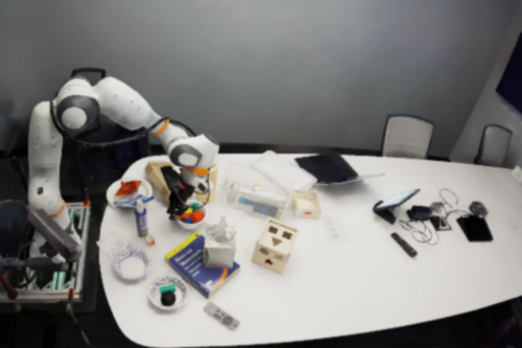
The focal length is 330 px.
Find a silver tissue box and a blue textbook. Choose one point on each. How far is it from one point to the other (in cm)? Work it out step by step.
Silver tissue box: pixel (213, 251), depth ≈ 120.3 cm
Blue textbook: pixel (193, 269), depth ≈ 126.7 cm
Difference in the image plane ≈ 10.7 cm
Depth difference = 126.7 - 120.3 = 6.4 cm
Straight-line distance = sqrt(difference in the image plane^2 + depth difference^2) = sqrt(10.7^2 + 6.4^2) = 12.5 cm
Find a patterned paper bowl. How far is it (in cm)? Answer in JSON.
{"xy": [140, 262], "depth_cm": 131.2}
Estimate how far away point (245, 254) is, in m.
1.397
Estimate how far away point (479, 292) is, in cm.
134.5
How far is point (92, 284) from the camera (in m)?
1.211
